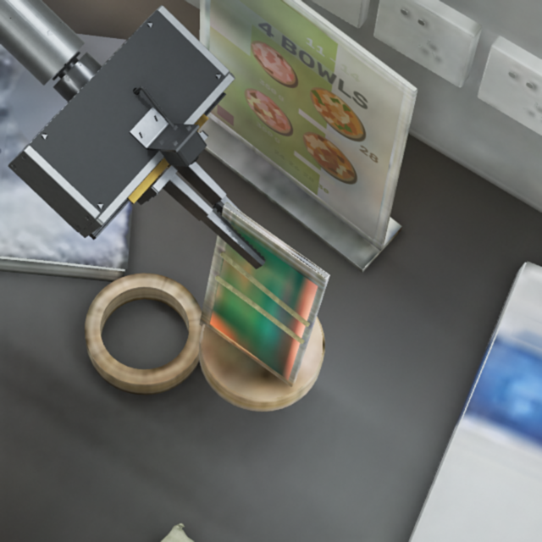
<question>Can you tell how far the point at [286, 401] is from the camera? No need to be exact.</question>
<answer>1.7 m</answer>
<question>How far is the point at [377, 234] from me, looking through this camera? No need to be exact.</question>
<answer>1.8 m</answer>
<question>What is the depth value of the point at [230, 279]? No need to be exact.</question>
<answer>1.6 m</answer>
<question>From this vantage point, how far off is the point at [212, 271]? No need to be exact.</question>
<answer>1.6 m</answer>
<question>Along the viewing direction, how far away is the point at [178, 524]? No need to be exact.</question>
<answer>1.7 m</answer>
